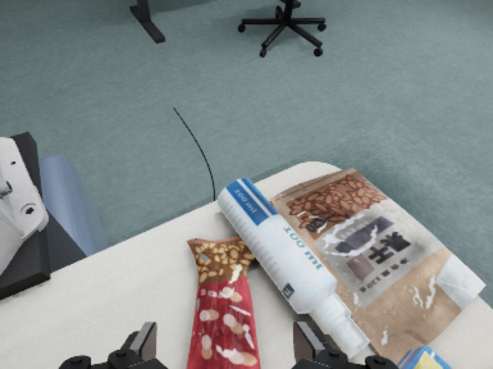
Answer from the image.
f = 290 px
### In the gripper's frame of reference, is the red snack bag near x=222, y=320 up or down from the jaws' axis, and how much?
Down 1.2 cm.

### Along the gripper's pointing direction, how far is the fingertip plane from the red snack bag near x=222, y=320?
5.4 cm.

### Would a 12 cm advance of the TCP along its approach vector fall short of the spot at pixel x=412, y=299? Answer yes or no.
No.

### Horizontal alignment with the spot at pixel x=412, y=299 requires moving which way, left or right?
Right.

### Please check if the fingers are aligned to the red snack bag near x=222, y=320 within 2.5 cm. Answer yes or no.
Yes.

